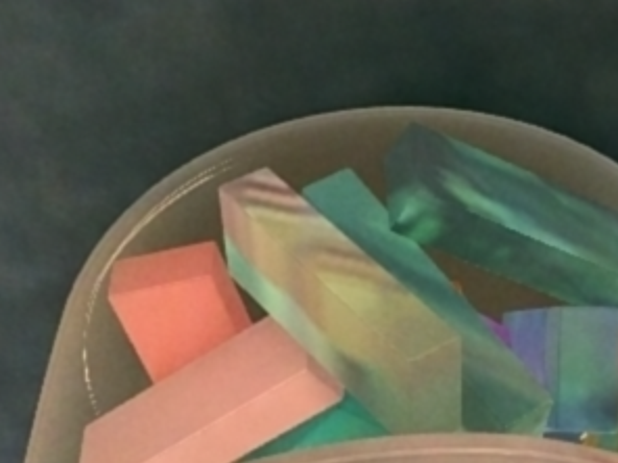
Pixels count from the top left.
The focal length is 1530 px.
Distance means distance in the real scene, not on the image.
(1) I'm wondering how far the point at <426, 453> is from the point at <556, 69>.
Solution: approx. 6.6 cm
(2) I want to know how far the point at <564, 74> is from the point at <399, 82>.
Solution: approx. 2.1 cm
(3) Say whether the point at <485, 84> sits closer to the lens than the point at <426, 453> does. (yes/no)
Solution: no
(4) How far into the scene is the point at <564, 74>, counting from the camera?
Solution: approx. 19.1 cm
